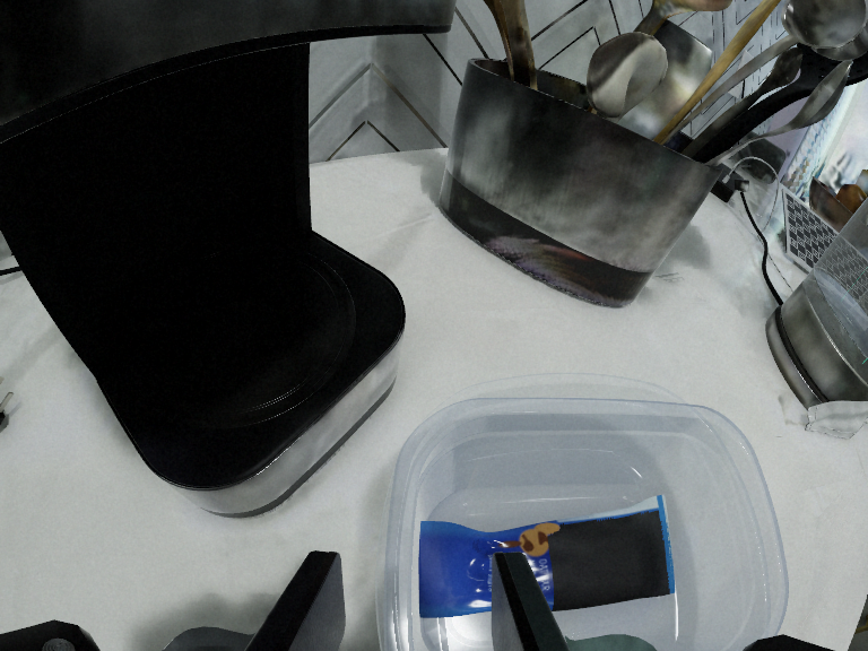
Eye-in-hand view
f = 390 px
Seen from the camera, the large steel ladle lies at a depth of 155 millimetres.
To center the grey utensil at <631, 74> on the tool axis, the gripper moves 128 millimetres to the right and 221 millimetres up.
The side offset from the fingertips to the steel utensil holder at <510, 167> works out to 55 millimetres to the right.
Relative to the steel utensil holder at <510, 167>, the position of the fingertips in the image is lower.
